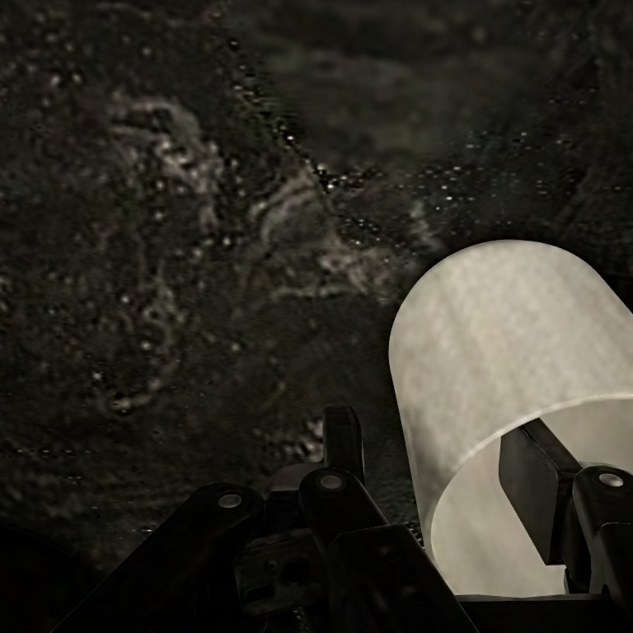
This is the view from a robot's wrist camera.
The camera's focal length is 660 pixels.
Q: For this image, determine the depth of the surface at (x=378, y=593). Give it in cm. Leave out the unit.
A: 8.6
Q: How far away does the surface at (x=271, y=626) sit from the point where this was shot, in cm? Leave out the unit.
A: 32.0
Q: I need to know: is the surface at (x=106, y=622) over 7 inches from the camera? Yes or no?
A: no
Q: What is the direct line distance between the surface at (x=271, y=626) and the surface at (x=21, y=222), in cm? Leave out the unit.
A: 22.3
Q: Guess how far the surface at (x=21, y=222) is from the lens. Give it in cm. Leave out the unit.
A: 20.9
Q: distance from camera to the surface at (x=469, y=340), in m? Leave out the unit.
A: 0.171
